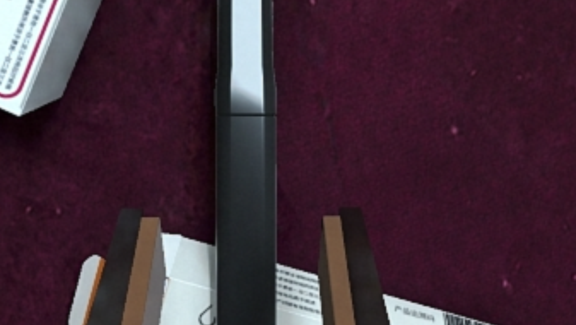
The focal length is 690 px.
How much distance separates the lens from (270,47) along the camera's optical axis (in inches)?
6.55

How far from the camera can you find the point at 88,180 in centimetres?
18.8

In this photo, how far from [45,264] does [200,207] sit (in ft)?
0.156

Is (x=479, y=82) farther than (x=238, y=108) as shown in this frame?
Yes

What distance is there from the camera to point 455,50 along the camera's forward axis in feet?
0.606

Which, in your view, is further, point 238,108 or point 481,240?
point 481,240

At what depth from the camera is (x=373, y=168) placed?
191mm

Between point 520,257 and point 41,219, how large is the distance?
0.445ft

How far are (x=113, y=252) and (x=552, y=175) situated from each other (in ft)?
0.433

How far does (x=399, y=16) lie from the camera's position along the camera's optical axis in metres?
0.182

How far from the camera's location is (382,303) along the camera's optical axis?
10.3cm

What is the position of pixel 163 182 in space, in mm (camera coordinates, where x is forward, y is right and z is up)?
(189, -35, -5)

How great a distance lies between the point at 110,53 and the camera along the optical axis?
181 millimetres

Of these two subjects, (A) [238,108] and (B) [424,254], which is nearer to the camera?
(A) [238,108]

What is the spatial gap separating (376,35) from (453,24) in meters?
0.020

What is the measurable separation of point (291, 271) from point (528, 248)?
68mm

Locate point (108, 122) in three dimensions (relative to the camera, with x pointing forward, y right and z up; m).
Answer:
(0.185, -0.049, 0.011)

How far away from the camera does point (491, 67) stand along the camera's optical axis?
0.611 feet

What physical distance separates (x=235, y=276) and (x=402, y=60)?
0.072 metres

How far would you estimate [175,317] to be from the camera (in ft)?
0.590

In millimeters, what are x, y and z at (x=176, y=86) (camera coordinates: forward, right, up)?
(184, -30, 20)
